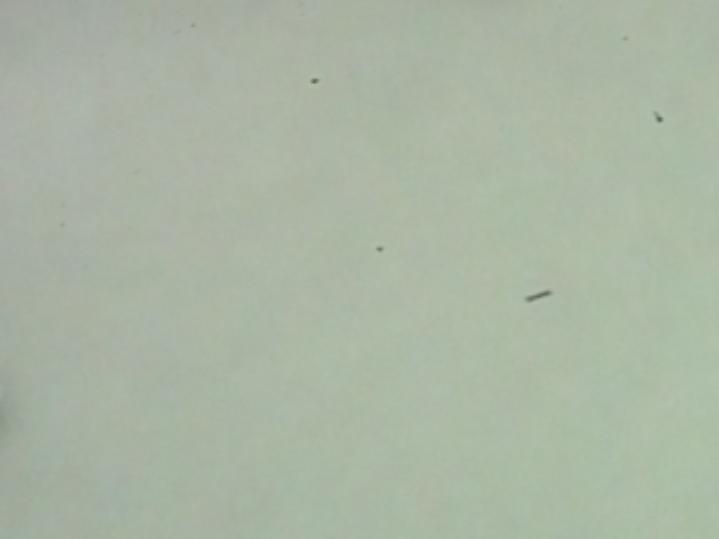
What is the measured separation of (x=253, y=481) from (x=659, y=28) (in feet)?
0.56

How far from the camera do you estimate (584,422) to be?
0.16 meters

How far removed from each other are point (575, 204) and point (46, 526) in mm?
131

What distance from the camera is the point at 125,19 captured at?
26.6cm

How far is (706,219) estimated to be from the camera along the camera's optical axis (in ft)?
0.62

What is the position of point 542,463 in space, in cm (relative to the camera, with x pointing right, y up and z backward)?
(3.2, -3.5, -15.5)

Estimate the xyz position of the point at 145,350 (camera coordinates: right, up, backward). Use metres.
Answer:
(-0.044, -0.017, -0.180)

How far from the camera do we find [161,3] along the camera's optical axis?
0.27 metres

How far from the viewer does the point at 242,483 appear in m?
0.16

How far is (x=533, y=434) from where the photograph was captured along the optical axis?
159 mm

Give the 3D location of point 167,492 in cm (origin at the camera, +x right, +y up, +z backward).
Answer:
(-3.5, -4.1, -15.8)

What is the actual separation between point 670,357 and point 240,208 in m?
0.10

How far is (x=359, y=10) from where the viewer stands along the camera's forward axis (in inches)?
10.09

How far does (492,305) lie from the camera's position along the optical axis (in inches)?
7.06

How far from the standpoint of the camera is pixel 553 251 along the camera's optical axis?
0.614ft

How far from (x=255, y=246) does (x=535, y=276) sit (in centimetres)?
6.1
